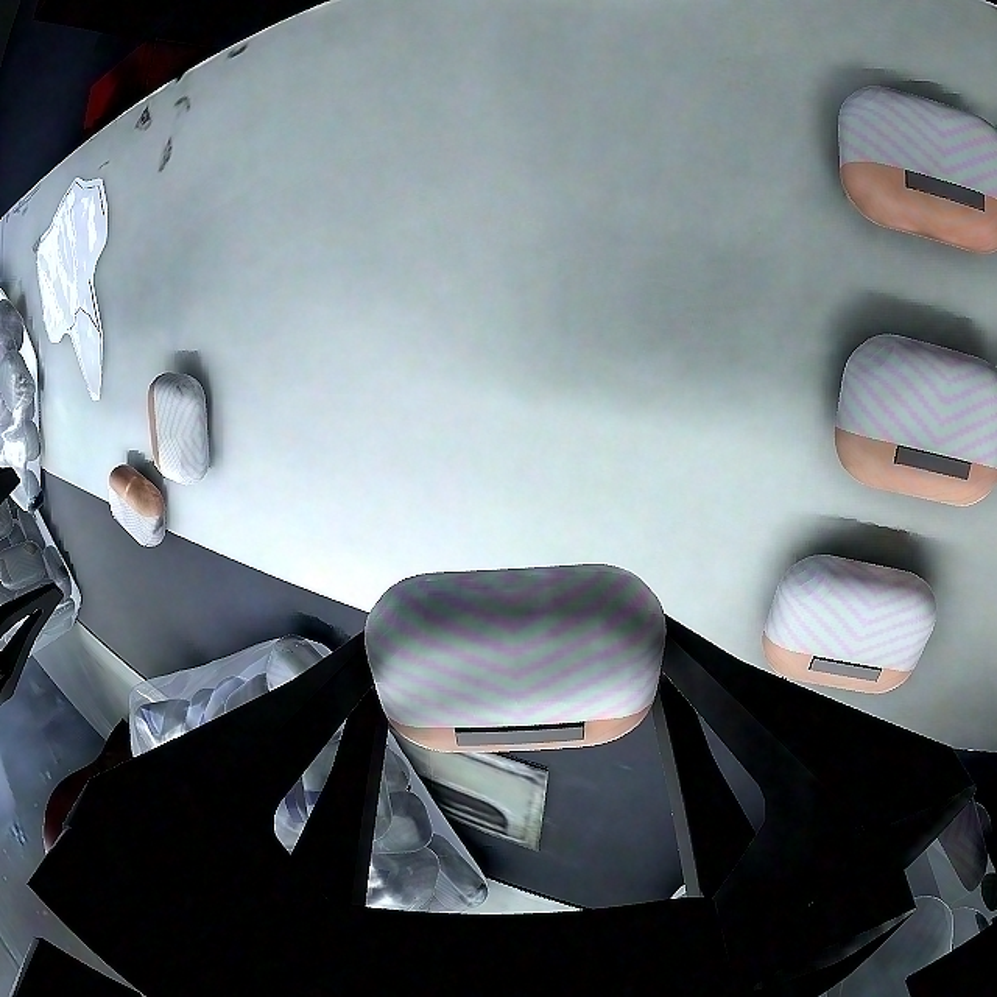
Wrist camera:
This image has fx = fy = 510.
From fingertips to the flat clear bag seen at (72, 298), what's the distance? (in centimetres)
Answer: 42.2cm from the fingertips.
